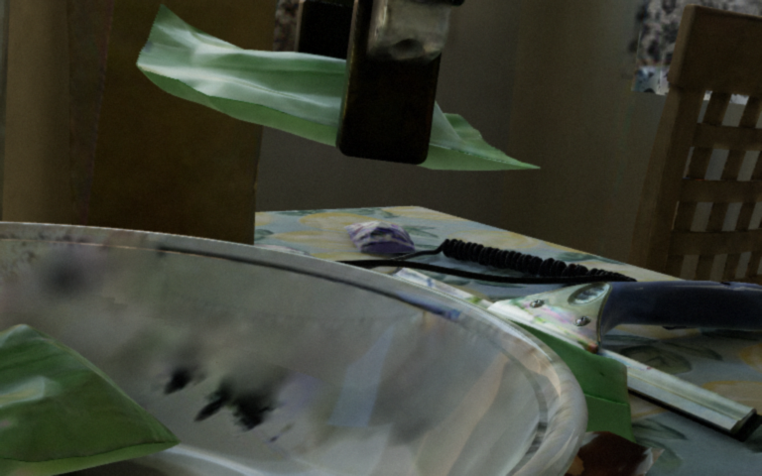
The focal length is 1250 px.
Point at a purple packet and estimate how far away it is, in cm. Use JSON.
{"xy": [385, 236], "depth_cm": 87.3}
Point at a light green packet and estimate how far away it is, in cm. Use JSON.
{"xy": [292, 94], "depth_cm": 32.0}
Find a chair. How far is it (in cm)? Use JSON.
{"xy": [723, 42], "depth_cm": 131.2}
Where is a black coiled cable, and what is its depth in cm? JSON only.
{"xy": [576, 273], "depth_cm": 81.2}
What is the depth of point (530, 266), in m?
0.832
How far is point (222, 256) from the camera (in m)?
0.499
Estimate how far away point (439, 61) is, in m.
0.295
